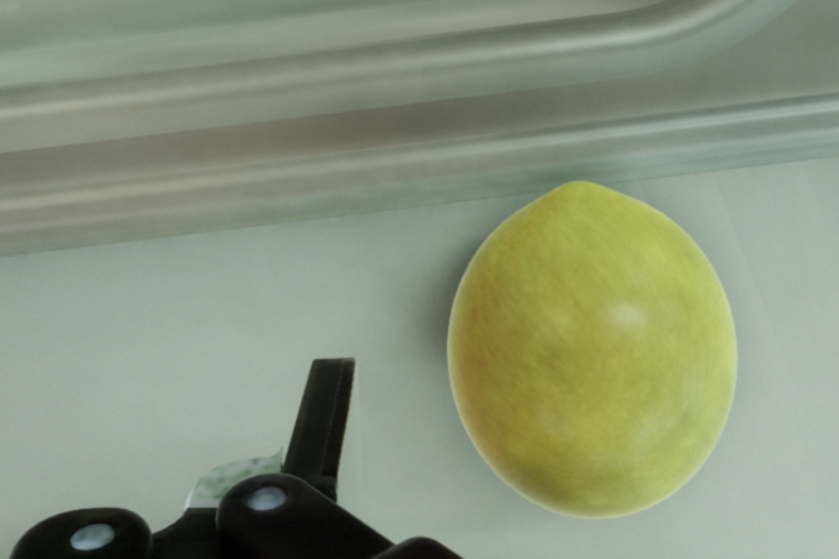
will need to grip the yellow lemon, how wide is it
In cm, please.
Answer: Approximately 5.6 cm.
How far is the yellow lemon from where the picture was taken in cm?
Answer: Approximately 17.0 cm.
